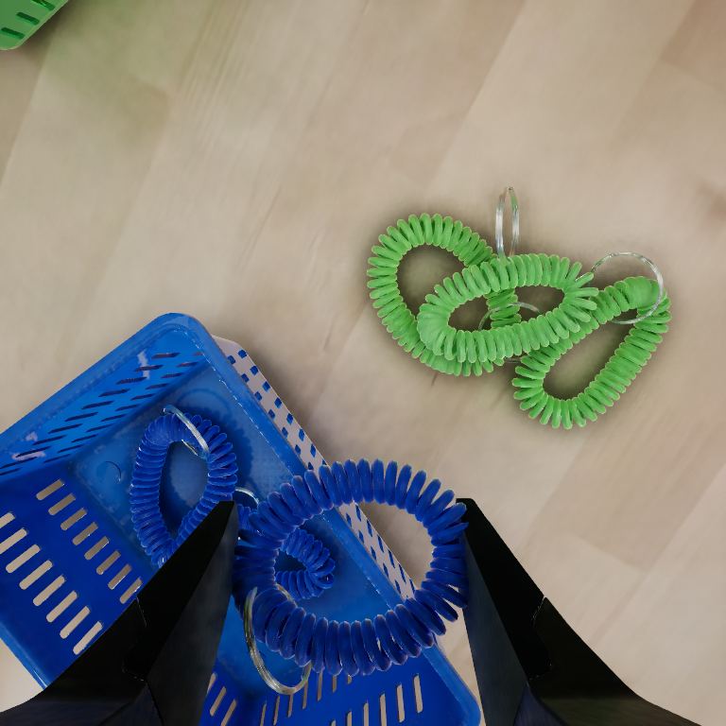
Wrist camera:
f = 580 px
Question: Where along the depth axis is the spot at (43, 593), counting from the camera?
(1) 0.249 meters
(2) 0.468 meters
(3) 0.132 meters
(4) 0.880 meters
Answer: 1

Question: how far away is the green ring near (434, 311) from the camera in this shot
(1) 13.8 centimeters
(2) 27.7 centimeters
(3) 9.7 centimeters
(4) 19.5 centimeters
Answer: 4

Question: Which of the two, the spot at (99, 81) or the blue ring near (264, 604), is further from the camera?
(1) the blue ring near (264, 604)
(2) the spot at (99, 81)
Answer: 2

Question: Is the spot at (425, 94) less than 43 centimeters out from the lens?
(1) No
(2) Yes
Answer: 2

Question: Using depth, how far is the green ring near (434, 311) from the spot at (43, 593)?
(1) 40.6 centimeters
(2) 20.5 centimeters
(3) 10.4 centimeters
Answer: 2

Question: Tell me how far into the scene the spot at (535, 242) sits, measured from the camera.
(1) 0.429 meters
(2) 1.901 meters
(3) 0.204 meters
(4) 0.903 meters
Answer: 3

